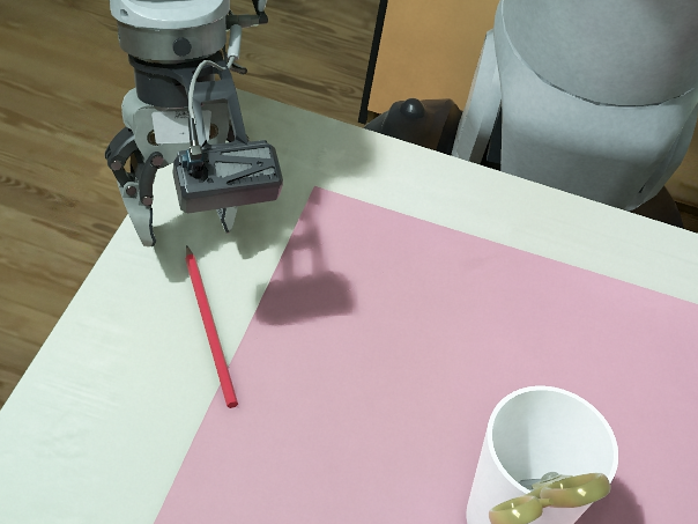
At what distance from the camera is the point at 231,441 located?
76.7 cm

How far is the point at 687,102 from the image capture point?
42.11 inches

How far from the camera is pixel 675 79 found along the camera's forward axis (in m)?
1.024

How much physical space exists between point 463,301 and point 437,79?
1348 mm

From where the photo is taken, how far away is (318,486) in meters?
0.752

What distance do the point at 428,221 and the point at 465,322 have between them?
110 millimetres

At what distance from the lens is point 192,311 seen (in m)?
0.839

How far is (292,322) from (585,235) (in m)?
0.280

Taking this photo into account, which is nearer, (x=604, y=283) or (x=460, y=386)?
(x=460, y=386)

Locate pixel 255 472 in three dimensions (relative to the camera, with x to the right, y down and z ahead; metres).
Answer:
(-0.065, 0.147, 0.753)

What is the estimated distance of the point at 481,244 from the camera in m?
0.918

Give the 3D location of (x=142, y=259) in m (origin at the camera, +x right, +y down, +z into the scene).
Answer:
(-0.166, -0.002, 0.866)

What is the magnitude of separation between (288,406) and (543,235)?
29.0 centimetres

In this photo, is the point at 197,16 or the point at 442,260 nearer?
the point at 197,16

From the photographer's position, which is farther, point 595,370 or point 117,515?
point 595,370

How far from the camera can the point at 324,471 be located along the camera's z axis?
2.494 feet

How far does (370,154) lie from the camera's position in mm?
976
